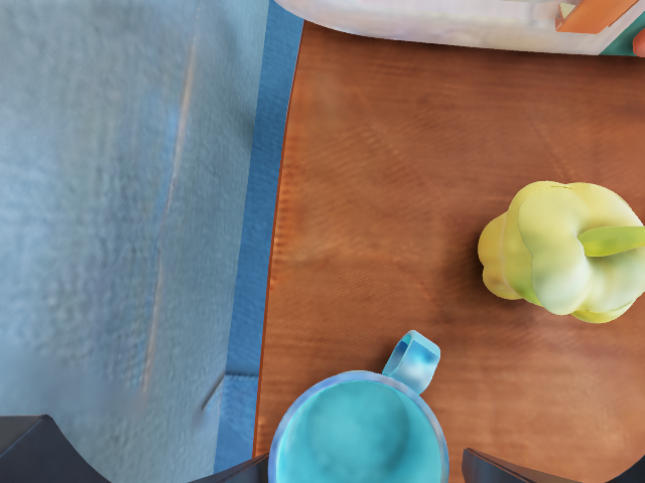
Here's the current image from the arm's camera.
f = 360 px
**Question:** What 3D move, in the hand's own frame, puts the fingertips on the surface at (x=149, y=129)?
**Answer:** 13.0 centimetres left; 12.0 centimetres up; 12.5 centimetres forward.

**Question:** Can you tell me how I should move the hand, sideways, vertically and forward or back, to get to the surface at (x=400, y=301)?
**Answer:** 1.6 centimetres right; 4.5 centimetres up; 4.6 centimetres forward.

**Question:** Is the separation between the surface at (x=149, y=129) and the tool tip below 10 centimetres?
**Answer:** No.

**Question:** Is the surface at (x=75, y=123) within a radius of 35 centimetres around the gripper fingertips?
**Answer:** Yes.

